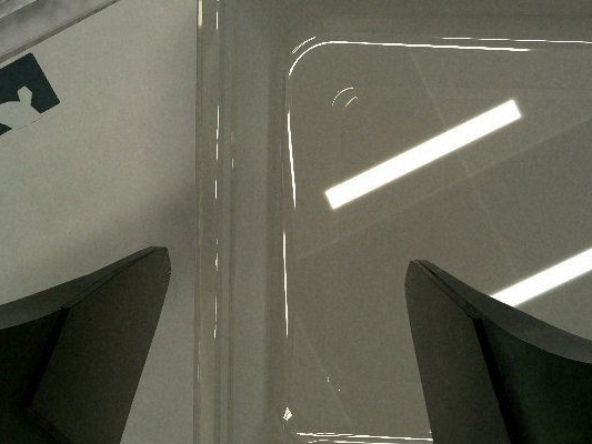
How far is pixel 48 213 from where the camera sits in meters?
0.266

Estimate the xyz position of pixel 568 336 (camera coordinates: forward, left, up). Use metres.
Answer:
(0.083, -0.050, -0.021)

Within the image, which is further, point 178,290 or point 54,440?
point 178,290

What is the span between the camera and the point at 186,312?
0.887 ft

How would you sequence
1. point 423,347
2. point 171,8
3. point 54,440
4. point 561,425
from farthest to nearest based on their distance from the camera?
1. point 171,8
2. point 423,347
3. point 54,440
4. point 561,425

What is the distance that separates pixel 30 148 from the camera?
0.264 metres

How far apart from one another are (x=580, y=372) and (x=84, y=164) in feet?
0.880

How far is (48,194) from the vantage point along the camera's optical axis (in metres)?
0.266

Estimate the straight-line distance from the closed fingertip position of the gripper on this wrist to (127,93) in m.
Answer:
0.177

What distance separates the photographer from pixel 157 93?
0.867 feet

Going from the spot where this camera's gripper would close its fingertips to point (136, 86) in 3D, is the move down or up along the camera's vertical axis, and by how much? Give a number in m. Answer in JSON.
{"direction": "up", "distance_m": 0.091}

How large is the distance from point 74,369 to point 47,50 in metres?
0.241

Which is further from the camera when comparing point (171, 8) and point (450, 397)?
point (171, 8)

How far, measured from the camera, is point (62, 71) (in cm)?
26.3

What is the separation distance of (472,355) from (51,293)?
0.093 metres

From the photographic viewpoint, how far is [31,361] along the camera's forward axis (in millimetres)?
79

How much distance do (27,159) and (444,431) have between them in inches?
10.54

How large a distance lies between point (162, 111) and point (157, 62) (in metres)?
0.029

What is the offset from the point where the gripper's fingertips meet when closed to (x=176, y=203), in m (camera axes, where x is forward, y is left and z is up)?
(0.124, 0.068, 0.020)

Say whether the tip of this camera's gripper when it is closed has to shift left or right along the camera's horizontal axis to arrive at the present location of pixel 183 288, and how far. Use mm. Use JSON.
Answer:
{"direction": "left", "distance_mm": 64}

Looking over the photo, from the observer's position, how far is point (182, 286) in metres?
0.270

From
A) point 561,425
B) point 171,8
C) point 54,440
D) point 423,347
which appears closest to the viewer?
point 561,425

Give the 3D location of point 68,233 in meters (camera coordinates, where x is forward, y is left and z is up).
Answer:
(0.267, 0.140, -0.007)

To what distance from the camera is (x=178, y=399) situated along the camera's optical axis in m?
0.273

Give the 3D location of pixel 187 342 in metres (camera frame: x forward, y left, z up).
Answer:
(0.271, 0.067, -0.074)

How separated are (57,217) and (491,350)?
257 millimetres

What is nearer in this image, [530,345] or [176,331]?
[530,345]
